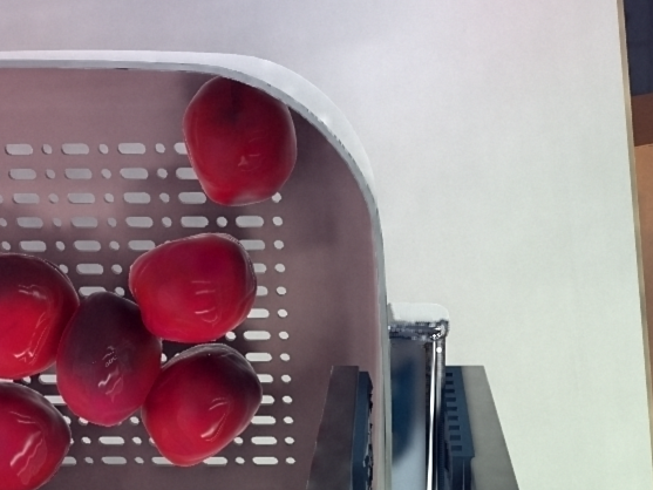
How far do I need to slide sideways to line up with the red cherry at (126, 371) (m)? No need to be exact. left by 0.07
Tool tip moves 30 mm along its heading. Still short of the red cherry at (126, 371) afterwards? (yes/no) No
